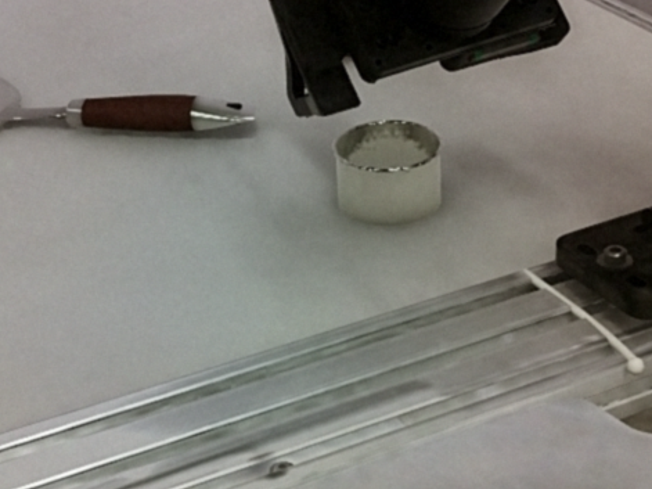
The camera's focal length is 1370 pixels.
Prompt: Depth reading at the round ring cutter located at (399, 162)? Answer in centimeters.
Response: around 77.3 centimetres

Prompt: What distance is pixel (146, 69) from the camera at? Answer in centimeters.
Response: around 93.5 centimetres

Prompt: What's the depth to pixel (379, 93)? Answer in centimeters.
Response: around 88.0 centimetres

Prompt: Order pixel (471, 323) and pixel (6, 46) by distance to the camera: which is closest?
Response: pixel (471, 323)

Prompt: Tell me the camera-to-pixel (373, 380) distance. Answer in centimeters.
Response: around 60.4 centimetres

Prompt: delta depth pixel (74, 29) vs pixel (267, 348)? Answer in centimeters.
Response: around 36.9 centimetres

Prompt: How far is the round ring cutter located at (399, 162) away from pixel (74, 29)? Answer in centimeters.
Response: around 34.6 centimetres

